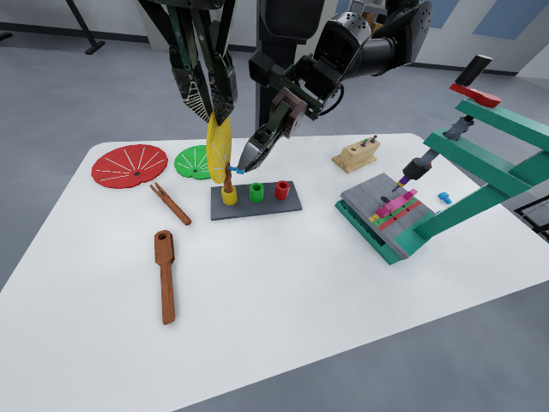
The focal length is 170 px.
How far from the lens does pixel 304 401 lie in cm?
77.4

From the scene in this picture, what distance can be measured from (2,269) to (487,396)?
2.68m

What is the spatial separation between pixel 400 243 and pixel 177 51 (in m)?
0.45

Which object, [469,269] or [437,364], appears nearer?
[469,269]

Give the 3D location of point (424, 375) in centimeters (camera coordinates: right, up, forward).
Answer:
(78.3, -88.6, 87.5)

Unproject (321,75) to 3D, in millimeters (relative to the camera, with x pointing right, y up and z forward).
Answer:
(93, 261, 334)

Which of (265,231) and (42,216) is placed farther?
(42,216)

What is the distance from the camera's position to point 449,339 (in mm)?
982

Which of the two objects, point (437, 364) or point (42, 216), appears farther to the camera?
point (42, 216)

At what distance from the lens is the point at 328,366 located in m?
0.85

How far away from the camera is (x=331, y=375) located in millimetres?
835

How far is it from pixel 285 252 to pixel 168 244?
232 millimetres

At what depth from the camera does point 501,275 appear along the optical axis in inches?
15.06

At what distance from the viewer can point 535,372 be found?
938 millimetres

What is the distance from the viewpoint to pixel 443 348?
0.95m

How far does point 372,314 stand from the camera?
308 mm

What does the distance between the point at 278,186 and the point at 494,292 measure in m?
0.52
